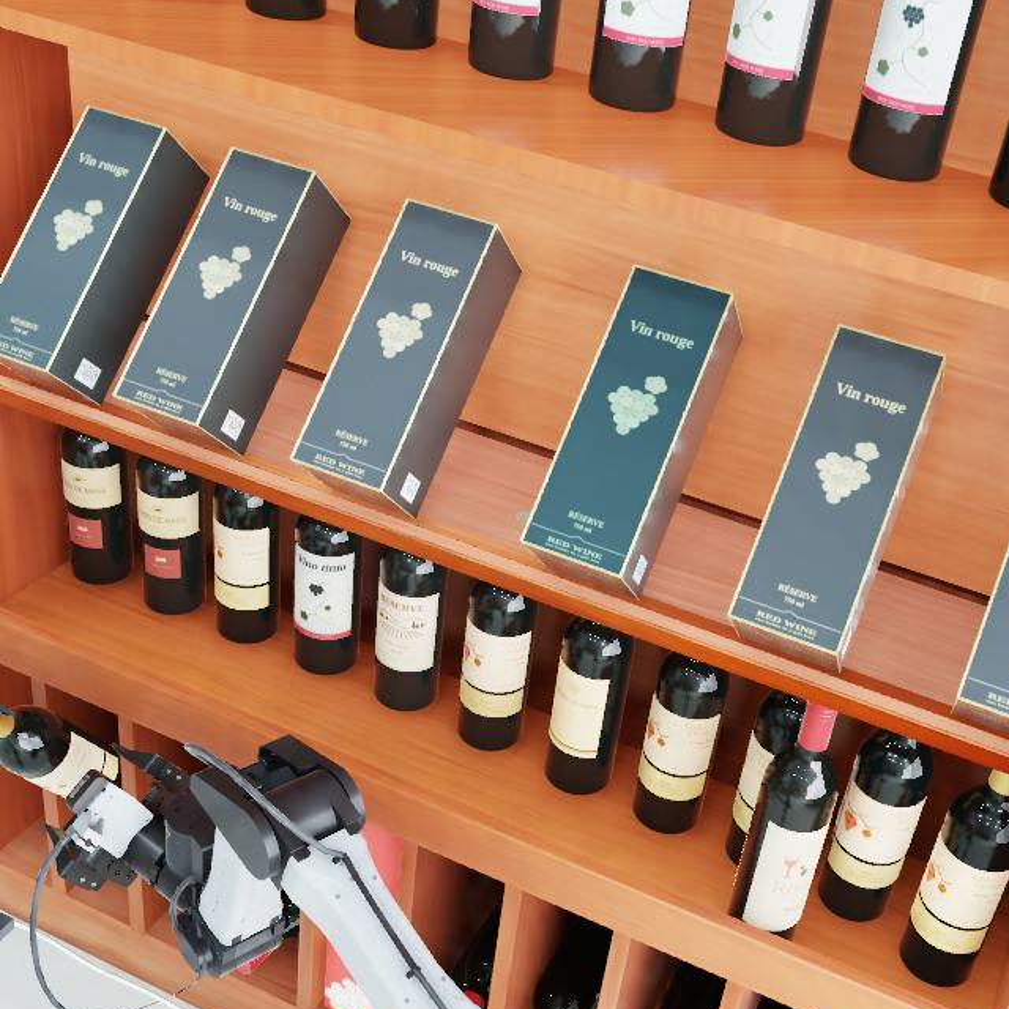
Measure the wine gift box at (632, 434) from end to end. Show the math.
True size ≈ 27.7 cm
Opposite edges: (576, 576), (695, 280)
Size in pixels = √((695 − 576)² + (576 − 280)²) = 319 px
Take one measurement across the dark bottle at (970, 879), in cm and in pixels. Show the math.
True size ≈ 7.4 cm
Opposite edges: (927, 863), (1005, 893)
Size in pixels = √((1005 − 927)² + (893 − 863)²) = 84 px
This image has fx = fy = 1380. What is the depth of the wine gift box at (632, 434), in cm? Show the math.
Depth = focal length × true size ÷ size in pixels = 1380 × 27.7 ÷ 319 = 119.8 cm
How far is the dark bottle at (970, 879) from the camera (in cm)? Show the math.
Depth = focal length × true size ÷ size in pixels = 1380 × 7.4 ÷ 84 = 121.6 cm
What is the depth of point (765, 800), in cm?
125.8
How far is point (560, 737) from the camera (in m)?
1.46
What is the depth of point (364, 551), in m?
1.59
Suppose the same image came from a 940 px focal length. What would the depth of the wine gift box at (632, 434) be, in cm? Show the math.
Depth = focal length × true size ÷ size in pixels = 940 × 27.7 ÷ 319 = 81.6 cm
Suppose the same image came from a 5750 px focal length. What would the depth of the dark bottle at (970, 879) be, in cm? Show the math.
Depth = focal length × true size ÷ size in pixels = 5750 × 7.4 ÷ 84 = 506.5 cm
